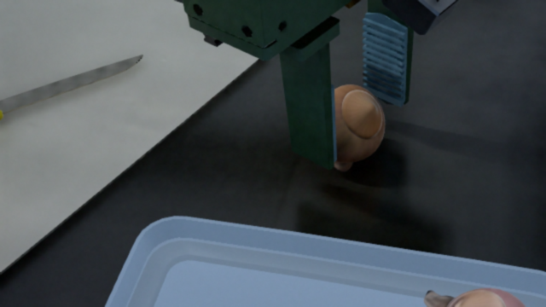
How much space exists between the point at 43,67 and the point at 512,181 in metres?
0.282

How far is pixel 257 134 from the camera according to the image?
45.1 centimetres

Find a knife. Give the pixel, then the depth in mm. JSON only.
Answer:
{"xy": [29, 96], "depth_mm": 476}

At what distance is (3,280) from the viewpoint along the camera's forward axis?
38.6cm

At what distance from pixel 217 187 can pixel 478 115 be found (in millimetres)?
146

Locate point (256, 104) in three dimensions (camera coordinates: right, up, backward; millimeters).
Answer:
(-9, 28, -470)

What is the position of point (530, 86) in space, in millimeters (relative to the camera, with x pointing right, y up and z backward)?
(143, 37, -465)

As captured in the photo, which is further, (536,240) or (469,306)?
(536,240)

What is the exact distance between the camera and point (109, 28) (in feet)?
1.744

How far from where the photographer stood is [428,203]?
15.90 inches

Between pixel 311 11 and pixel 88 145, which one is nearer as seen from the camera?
pixel 311 11

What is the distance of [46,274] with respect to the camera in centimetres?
38.7

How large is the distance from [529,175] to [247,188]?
0.459ft

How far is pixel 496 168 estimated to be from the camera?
41.8cm

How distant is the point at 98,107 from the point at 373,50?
161mm

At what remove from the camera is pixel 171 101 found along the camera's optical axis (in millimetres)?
471

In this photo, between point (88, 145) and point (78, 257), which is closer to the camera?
point (78, 257)

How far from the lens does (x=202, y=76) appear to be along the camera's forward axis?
1.598 ft
